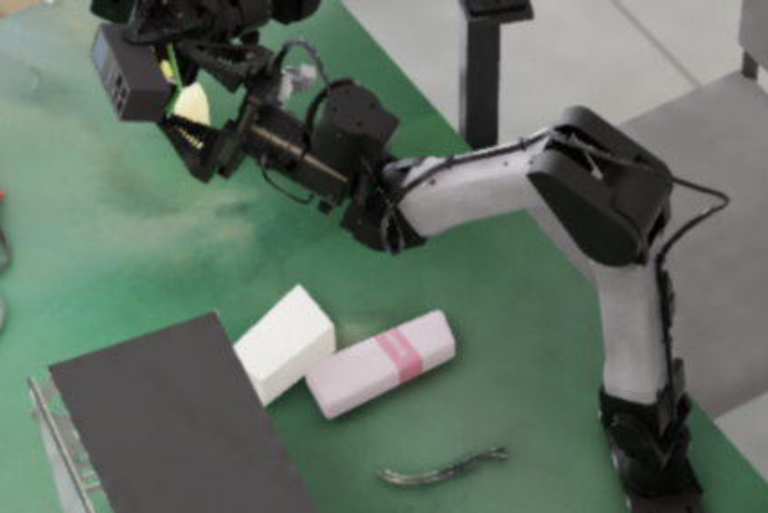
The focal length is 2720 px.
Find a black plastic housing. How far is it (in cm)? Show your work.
Position in the image: (121, 69)
Opposite edges: (107, 23), (152, 122)
Span in the image = √((152 - 107)² + (122 - 23)²) = 109 px
True span ≈ 11.0 cm
Distance = focal length × true span / span in the image = 2720 × 11.0 / 109 = 274.5 cm
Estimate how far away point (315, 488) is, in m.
2.76
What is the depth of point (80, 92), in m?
3.13
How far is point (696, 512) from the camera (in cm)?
271.2
